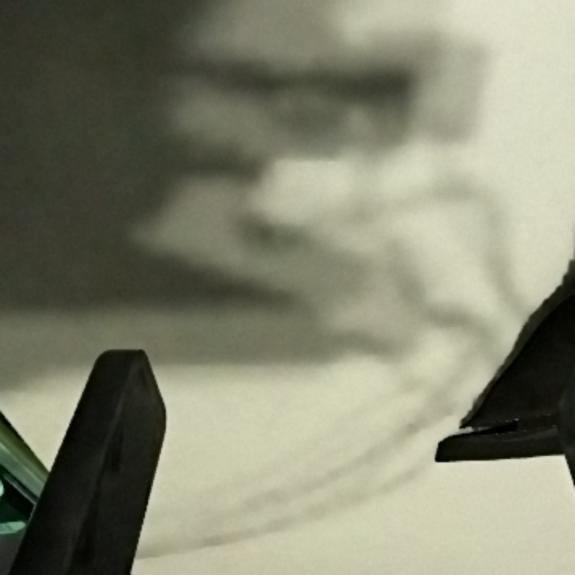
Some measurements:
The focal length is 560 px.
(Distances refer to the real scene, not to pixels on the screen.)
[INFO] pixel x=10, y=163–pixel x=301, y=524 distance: 27.8 centimeters.
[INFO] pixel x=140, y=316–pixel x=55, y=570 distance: 16.5 centimeters.
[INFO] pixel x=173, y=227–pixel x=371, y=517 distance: 24.8 centimeters.
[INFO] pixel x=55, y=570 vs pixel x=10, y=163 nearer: Pixel x=55, y=570.
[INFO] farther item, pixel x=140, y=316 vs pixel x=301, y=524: Pixel x=301, y=524.
